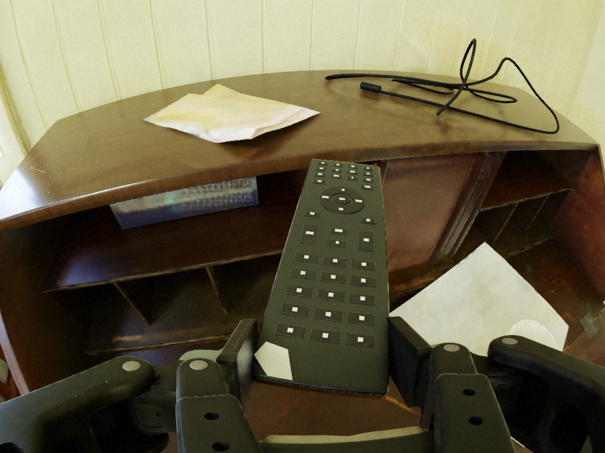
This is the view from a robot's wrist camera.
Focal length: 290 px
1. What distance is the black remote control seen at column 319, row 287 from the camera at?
12.3 cm.
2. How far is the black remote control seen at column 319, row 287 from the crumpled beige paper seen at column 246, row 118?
20.7 cm.
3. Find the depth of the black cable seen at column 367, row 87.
34.7 cm.
